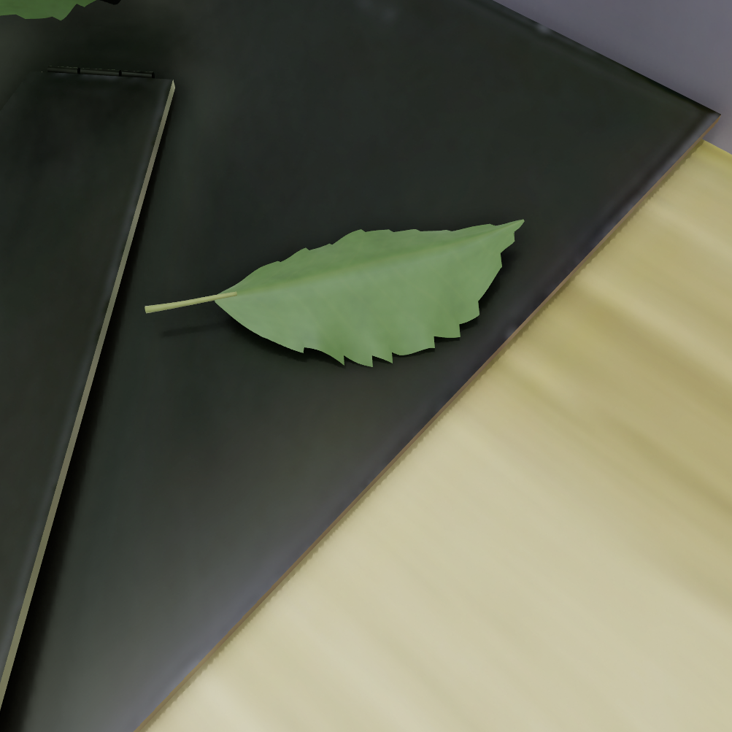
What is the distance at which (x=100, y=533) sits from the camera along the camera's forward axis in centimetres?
15.5

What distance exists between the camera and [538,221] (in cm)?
19.7

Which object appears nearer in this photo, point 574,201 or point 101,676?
point 101,676

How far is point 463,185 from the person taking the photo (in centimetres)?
20.4

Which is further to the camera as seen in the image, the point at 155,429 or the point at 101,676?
the point at 155,429

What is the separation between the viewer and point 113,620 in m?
0.146

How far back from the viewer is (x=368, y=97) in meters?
0.222

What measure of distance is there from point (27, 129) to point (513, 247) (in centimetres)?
13.3

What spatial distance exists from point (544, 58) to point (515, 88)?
1.7 centimetres

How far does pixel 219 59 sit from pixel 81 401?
12.3cm

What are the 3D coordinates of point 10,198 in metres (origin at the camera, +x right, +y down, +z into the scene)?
(-0.088, -0.041, 0.192)

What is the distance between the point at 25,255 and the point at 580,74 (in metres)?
0.161

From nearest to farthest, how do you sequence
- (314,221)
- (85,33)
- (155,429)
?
(155,429) → (314,221) → (85,33)

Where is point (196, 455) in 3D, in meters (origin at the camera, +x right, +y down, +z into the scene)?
(-0.036, 0.019, 0.164)

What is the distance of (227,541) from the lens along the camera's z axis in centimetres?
15.4

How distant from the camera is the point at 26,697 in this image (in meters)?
0.140

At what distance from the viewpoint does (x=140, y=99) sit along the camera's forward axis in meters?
0.215
